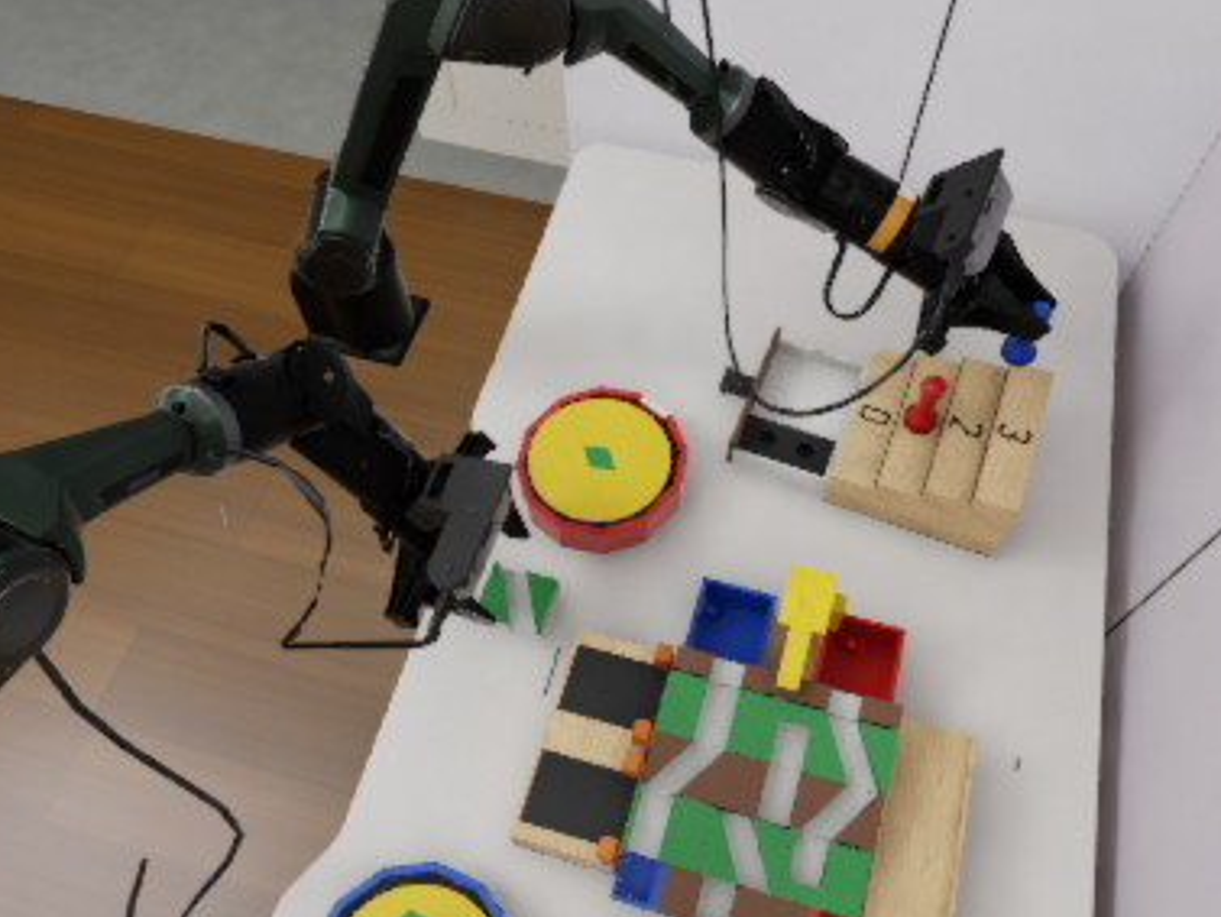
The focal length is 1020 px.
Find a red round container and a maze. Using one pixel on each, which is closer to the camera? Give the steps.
Red round container: pixel (639, 523), depth ≈ 86.9 cm
Maze: pixel (584, 717), depth ≈ 78.6 cm
Compare the depths: 78.6 < 86.9
Closer to the camera: maze
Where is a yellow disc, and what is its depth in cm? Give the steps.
Location: (591, 439)
Opposite edges: (528, 461), (670, 461)
Span in pixels = 670 - 528 = 142 px
True span ≈ 12.5 cm
Distance = focal length × true span / span in pixels = 1020 × 12.5 / 142 = 89.8 cm
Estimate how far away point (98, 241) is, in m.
2.056
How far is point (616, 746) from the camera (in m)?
0.775
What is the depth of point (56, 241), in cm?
205.6
